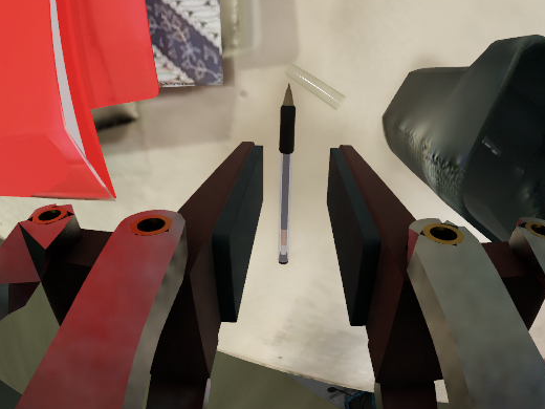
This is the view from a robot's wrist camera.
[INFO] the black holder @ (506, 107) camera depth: 14cm.
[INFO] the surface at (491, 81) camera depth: 11cm.
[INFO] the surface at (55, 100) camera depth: 15cm.
